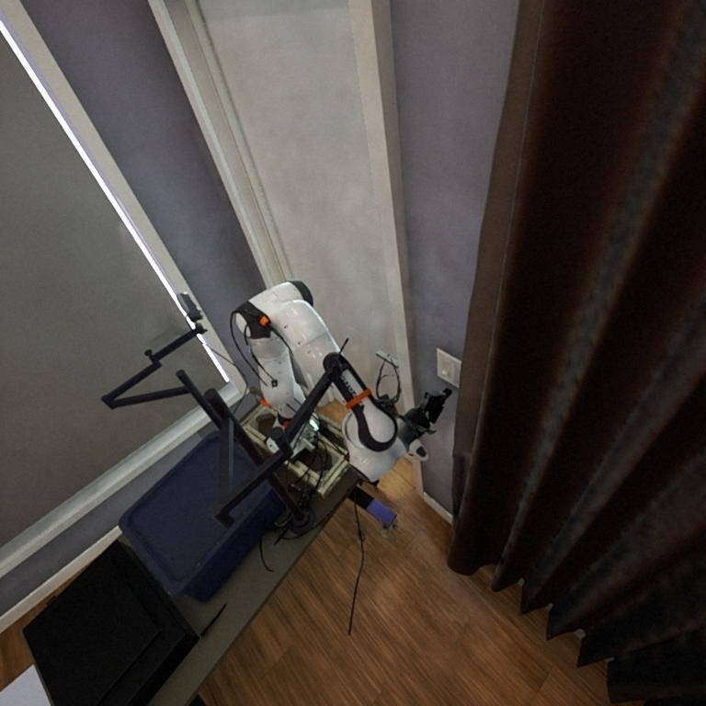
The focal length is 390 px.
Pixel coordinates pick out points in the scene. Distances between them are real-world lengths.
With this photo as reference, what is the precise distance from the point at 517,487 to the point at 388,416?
59.6cm

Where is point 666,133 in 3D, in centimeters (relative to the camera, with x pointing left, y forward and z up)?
(-31.7, 39.1, 22.2)

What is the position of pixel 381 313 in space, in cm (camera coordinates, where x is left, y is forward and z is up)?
(-10.5, 144.8, 14.7)

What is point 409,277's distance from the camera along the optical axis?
1039mm

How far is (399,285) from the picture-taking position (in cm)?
103.9

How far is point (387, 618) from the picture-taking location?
1.715 meters

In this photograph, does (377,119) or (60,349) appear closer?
(377,119)

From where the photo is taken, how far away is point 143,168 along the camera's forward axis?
1.405m

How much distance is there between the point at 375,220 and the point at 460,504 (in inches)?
48.49

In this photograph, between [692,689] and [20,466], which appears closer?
[692,689]

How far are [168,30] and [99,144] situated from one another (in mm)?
414

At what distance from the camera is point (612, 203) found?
1.783 feet

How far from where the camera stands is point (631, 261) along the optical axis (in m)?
0.469

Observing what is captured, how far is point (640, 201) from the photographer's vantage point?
0.442 metres

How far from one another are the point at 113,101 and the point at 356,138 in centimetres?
87.1

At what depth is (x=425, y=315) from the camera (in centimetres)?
108.8

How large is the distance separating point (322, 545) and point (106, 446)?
1166 mm

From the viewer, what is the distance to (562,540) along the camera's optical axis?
1.065m

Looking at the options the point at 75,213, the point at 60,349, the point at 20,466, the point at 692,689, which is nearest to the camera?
the point at 692,689

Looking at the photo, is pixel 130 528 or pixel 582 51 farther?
pixel 130 528

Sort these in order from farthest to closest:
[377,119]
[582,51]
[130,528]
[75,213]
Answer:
[75,213] > [130,528] > [377,119] > [582,51]

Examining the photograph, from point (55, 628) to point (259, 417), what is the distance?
0.884 metres

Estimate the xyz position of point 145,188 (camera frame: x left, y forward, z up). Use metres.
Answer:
(0.774, 1.440, 0.612)
